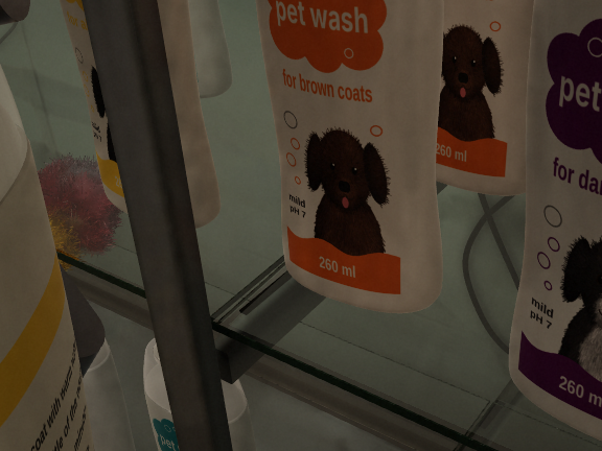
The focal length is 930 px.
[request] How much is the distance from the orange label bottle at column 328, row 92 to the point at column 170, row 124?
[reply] 6.1 cm
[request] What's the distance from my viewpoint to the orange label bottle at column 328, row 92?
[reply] 34.7 cm
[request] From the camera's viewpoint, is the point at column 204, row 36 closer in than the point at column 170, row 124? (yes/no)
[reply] no
